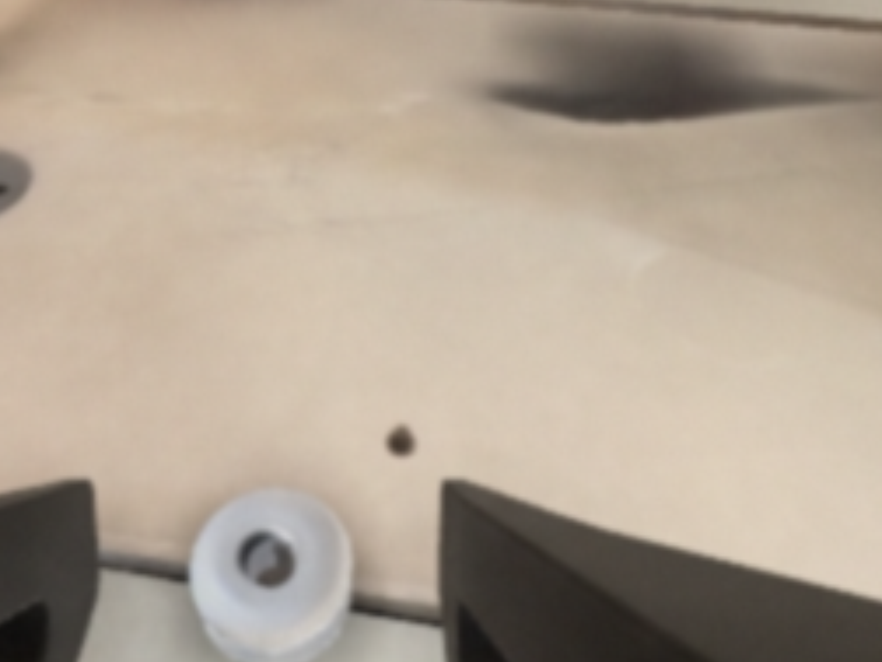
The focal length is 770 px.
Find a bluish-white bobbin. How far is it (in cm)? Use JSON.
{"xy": [320, 586], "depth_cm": 9.7}
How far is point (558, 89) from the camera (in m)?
0.194
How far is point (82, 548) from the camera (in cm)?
8.4
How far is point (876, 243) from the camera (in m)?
0.156
